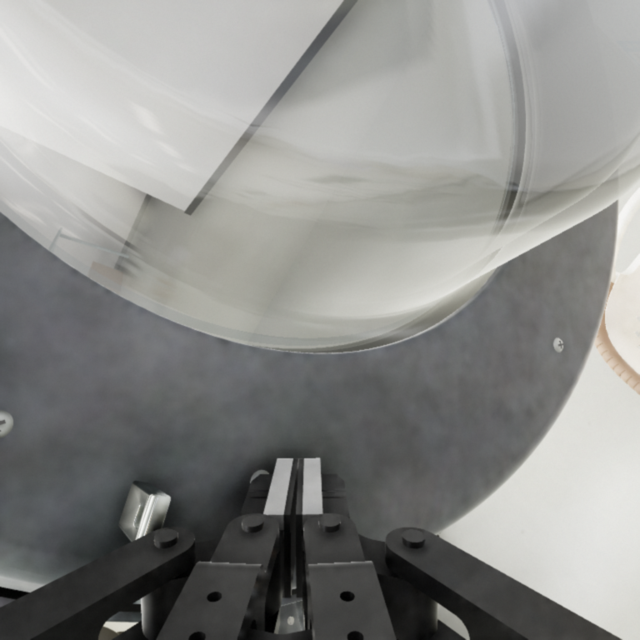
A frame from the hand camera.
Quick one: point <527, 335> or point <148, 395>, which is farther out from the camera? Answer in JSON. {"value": "point <527, 335>"}
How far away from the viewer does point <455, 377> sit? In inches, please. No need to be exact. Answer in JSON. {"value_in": 8}
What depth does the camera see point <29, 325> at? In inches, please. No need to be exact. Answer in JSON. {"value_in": 5}
